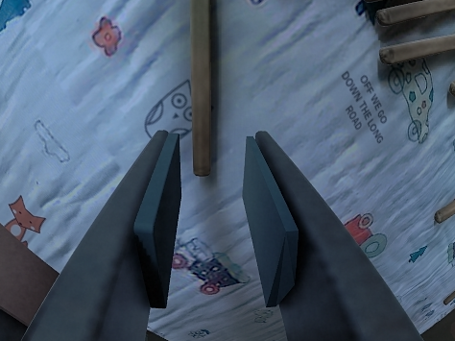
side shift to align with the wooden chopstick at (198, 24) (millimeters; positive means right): -4
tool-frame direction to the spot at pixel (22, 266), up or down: down
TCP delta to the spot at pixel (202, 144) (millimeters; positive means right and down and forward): -3, 0, 17
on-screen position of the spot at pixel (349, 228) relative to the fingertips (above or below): below
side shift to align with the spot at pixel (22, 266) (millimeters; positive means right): -166
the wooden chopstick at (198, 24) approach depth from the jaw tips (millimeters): 17
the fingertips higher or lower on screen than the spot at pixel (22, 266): higher
